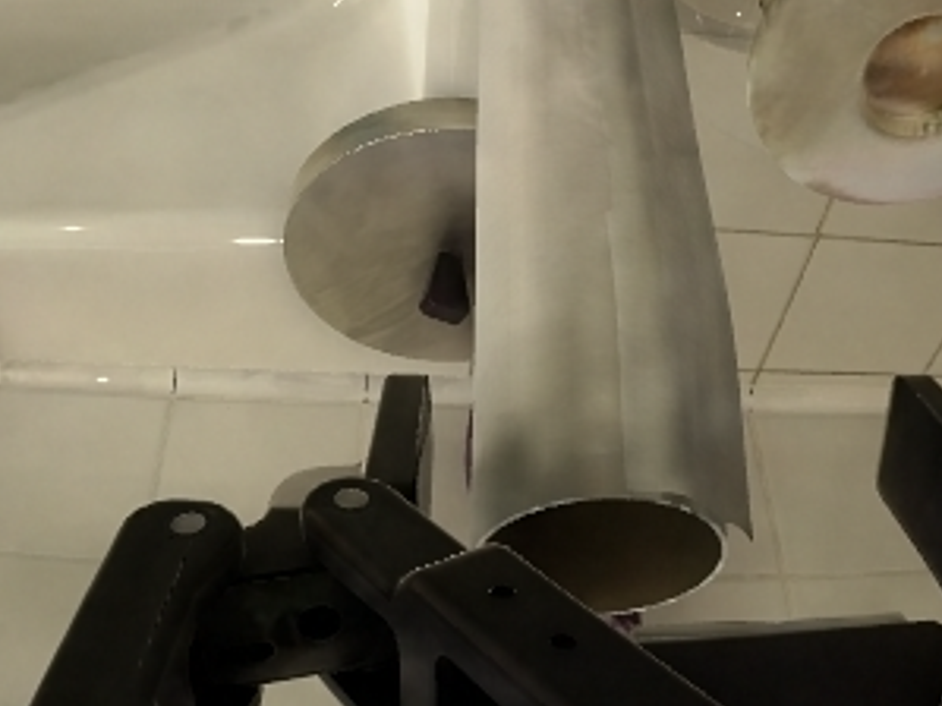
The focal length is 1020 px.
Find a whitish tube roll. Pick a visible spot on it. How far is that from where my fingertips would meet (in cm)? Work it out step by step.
Where the fingertips would meet: pixel (656, 401), depth: about 17.1 cm
Whitish tube roll: pixel (590, 212), depth: about 19.1 cm
Forward = object depth - fingertip depth = 19.1 - 17.1 = 2.0 cm
Right of the fingertips: about -0.9 cm
Down from the fingertips: about -3.5 cm
Straight-line distance = sqrt(forward^2 + right^2 + down^2) = sqrt(2.0^2 + (-0.9)^2 + (-3.5)^2) = 4.1 cm
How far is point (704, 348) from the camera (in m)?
0.180
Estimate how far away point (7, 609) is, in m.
0.468
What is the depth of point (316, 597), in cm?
11.2
